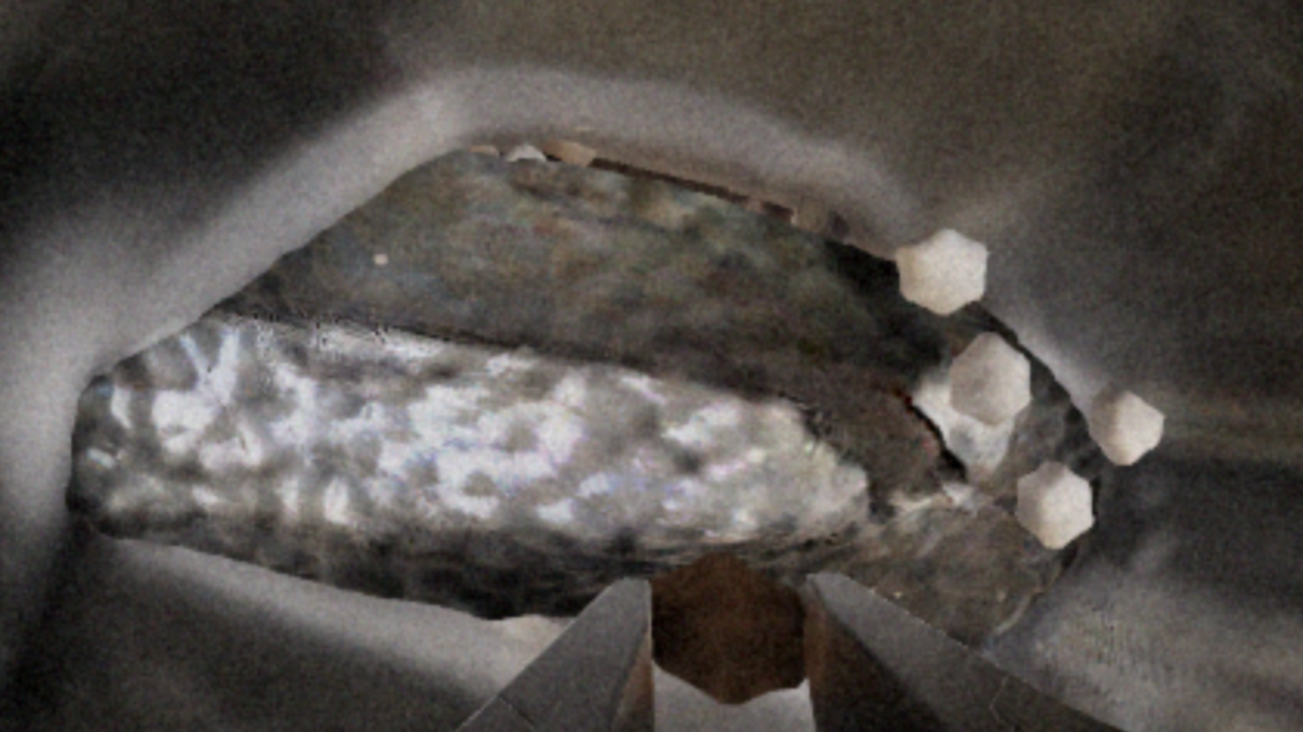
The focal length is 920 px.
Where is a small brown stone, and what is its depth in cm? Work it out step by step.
Location: (736, 615)
Endpoints: (725, 552), (731, 703)
Apparent size = √((731 − 725)² + (703 − 552)²) = 151 px
Physical size ≈ 1.8 cm
Depth = focal length × physical size / apparent size = 920 × 1.8 / 151 = 11.0 cm
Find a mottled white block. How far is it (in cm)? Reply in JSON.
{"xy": [541, 460], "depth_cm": 12.7}
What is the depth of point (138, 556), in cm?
13.6
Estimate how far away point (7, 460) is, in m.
0.101
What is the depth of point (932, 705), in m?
0.071
